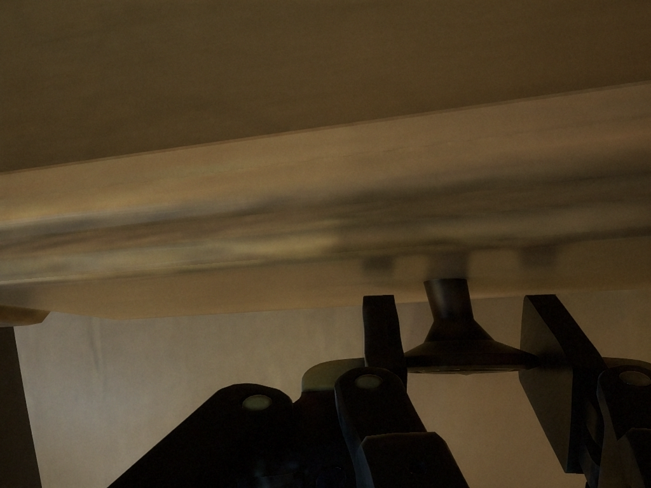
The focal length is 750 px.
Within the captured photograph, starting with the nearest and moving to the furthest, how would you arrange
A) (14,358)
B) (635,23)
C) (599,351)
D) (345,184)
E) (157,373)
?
(345,184)
(635,23)
(599,351)
(157,373)
(14,358)

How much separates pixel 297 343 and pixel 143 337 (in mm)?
102

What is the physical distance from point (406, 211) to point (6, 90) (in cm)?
20.1

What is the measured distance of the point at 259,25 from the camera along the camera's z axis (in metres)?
0.239

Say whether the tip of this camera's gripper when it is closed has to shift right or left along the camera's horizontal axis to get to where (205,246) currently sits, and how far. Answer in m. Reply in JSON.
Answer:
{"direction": "left", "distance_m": 0.052}

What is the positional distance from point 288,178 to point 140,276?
4.3 centimetres

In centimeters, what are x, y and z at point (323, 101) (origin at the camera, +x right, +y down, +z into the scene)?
(-0.1, -4.3, 22.7)

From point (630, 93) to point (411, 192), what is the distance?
1.35 inches

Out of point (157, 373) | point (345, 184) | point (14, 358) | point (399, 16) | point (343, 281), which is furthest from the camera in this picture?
point (14, 358)

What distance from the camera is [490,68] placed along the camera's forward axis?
21.1 cm

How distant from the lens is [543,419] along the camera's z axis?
0.502 feet

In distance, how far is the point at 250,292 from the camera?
0.580ft

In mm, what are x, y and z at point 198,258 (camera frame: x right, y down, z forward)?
(-24, 3, 141)

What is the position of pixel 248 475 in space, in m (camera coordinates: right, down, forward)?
(-0.012, 0.037, 0.120)

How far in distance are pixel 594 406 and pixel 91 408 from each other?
414 millimetres

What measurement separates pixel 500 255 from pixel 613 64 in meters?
0.095

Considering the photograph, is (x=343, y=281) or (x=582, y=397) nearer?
(x=582, y=397)

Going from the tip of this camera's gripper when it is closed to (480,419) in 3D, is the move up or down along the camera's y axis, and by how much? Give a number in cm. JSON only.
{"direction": "down", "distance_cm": 7.5}

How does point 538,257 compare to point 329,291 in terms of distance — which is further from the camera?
point 329,291

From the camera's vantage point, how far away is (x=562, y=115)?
0.110 meters

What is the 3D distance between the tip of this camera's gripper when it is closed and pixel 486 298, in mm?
253

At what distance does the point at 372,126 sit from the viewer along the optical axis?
0.120 meters

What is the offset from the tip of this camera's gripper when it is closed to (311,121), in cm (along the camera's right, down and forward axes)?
(-3.4, -5.8, 5.5)

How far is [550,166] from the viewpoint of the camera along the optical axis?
0.109m

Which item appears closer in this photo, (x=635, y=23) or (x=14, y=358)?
(x=635, y=23)

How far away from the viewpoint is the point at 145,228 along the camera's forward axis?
13.4 centimetres

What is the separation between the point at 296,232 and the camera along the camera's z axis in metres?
0.133
